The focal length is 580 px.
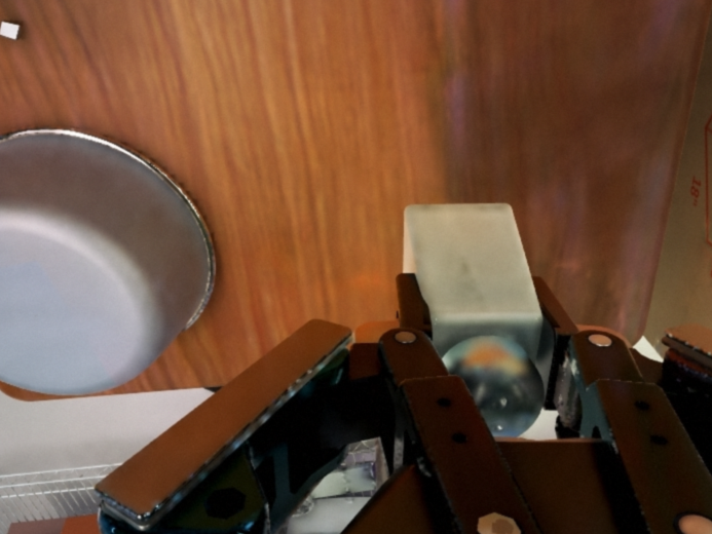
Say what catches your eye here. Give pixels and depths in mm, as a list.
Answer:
- metallic grey bowl [97,225]: 212 mm

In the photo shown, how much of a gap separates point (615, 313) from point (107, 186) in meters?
0.239

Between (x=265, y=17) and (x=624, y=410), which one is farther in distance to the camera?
(x=265, y=17)

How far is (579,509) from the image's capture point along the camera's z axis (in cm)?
8.3

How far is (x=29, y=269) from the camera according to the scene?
0.705ft

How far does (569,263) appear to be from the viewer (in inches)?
10.63

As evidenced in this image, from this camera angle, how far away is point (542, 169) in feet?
0.804

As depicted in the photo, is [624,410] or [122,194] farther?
[122,194]

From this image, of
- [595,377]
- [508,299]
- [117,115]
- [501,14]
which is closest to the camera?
[595,377]

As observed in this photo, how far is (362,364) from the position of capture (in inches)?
4.95

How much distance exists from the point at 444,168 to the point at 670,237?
0.511 feet

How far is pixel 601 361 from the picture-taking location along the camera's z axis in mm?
117

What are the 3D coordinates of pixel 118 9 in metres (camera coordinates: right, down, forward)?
(-0.086, -0.094, 0.213)

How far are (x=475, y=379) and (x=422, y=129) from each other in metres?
0.134

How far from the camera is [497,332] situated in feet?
0.472

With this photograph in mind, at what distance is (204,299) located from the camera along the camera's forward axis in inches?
10.95

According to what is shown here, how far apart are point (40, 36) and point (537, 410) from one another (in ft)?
0.709

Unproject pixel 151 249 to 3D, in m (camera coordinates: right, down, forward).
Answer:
(-0.079, -0.007, 0.226)
